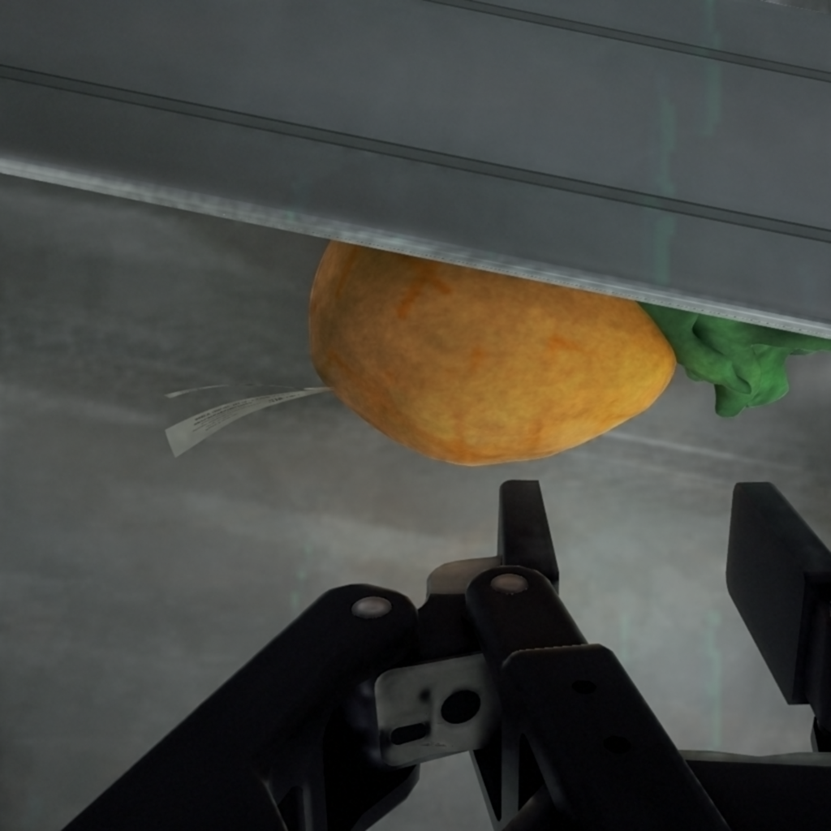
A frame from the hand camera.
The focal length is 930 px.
is the point at (283, 556) on the gripper's right side No
Right or left: which way to slide the gripper toward the point at (511, 306)? Left
Relative to the gripper, is the point at (34, 764) on the left? Yes
How far off is the point at (34, 764) from whoever took this picture? About 268 mm
What's the camera's distance to the point at (511, 306)? About 216 mm
